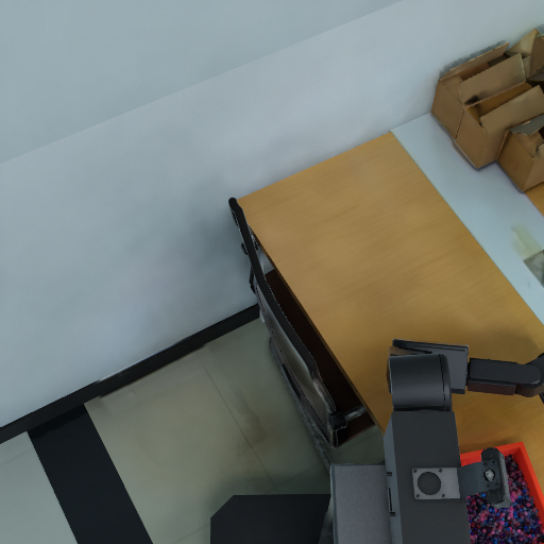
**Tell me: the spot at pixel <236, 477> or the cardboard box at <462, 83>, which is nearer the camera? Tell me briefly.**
The cardboard box at <462, 83> is in front.

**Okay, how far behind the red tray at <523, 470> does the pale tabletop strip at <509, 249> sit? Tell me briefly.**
0.34 metres more distance.

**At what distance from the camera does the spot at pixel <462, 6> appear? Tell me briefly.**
Approximately 2.35 metres.

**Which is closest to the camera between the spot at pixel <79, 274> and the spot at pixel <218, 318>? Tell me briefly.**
The closer one is the spot at pixel <79, 274>.

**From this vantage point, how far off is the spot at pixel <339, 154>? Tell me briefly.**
Around 2.60 metres.

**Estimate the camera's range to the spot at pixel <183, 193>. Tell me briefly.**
Estimated at 2.37 metres.

